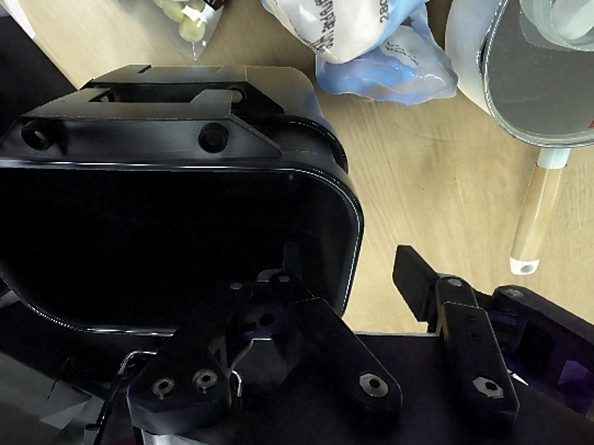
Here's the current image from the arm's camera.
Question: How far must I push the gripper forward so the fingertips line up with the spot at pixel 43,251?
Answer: ~1.8 centimeters

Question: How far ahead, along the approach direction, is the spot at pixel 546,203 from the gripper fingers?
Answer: ~13.0 centimeters

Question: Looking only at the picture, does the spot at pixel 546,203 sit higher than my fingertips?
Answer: Yes

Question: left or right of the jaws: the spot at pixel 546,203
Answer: Right

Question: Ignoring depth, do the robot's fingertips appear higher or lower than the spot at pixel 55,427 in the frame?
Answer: Higher

